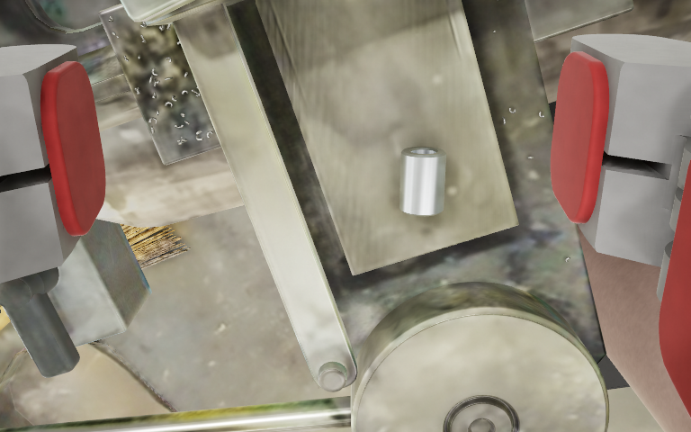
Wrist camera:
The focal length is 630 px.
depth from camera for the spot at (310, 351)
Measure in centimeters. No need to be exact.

22 cm

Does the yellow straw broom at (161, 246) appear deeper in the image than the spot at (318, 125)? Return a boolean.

True

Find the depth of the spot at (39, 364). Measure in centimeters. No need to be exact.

45 cm

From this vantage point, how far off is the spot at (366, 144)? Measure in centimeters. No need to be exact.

22 cm

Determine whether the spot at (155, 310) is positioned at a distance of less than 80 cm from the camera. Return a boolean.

False

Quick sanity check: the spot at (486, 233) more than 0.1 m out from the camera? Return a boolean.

True

